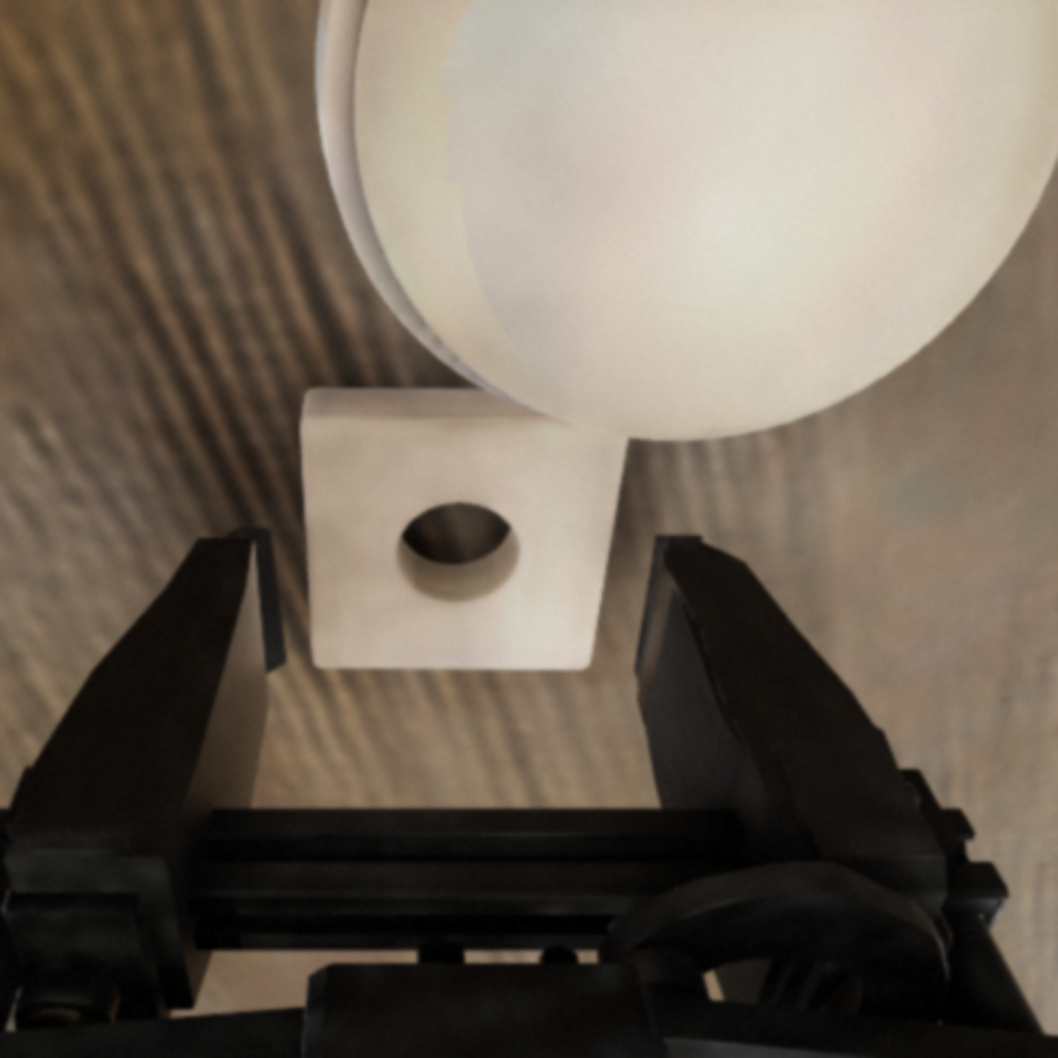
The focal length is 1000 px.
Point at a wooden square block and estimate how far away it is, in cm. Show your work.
Location: (375, 576)
Opposite edges: (306, 529), (612, 529)
Apparent size = 612 - 306 = 306 px
True size ≈ 4.2 cm
Distance = focal length × true size / apparent size = 1000 × 4.2 / 306 = 13.7 cm
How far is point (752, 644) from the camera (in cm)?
10.9
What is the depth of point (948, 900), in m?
0.094
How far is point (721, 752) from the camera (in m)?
0.103
